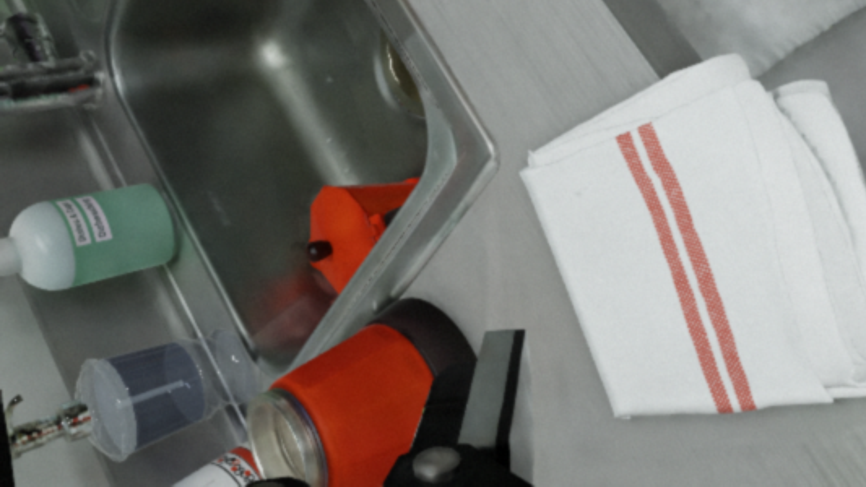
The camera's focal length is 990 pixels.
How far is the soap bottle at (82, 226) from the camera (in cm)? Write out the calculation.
Actual size: about 7.7 cm
Opposite edges: (76, 195), (93, 282)
Apparent size = sqrt((93 - 76)^2 + (282 - 195)^2) = 89 px
Distance = focal length * actual size / apparent size = 990 * 7.7 / 89 = 85.7 cm
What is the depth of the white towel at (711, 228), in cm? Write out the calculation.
Actual size: about 15.6 cm
Opposite edges: (657, 83), (778, 405)
Apparent size = sqrt((778 - 657)^2 + (405 - 83)^2) = 344 px
Distance = focal length * actual size / apparent size = 990 * 15.6 / 344 = 44.9 cm
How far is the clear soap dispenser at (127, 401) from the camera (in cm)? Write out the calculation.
Actual size: about 7.8 cm
Opposite edges: (117, 354), (139, 449)
Apparent size = sqrt((139 - 117)^2 + (449 - 354)^2) = 98 px
Distance = focal length * actual size / apparent size = 990 * 7.8 / 98 = 78.8 cm
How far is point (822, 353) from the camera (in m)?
0.422
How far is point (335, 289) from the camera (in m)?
0.893
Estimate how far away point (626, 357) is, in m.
0.510
